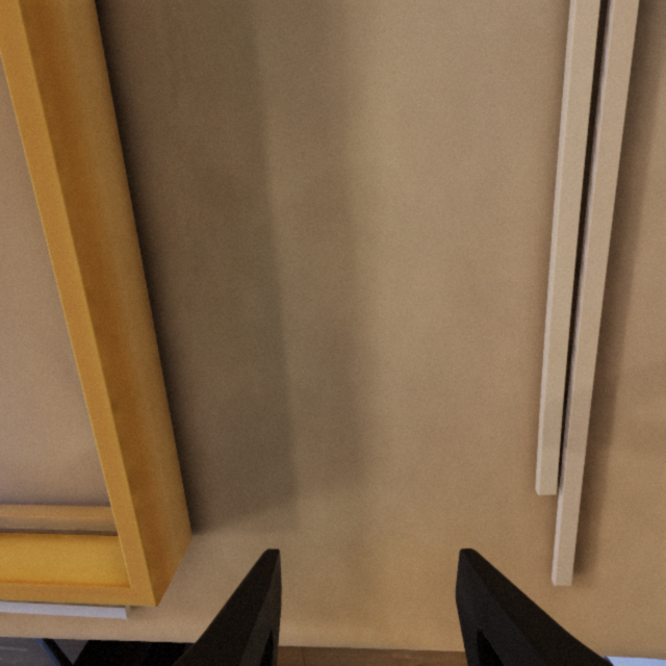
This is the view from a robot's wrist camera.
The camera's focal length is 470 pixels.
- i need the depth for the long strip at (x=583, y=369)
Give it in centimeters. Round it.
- The camera is 14 centimeters from the long strip at (x=583, y=369).
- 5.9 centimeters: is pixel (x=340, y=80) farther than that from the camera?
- Yep
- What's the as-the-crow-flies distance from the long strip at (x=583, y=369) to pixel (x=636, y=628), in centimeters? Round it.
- ~11 centimeters
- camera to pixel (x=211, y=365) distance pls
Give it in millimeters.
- It's roughly 152 millimeters from the lens.
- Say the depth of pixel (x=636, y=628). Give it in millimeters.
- That's 171 millimeters.
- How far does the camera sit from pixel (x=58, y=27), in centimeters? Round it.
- Roughly 11 centimeters.
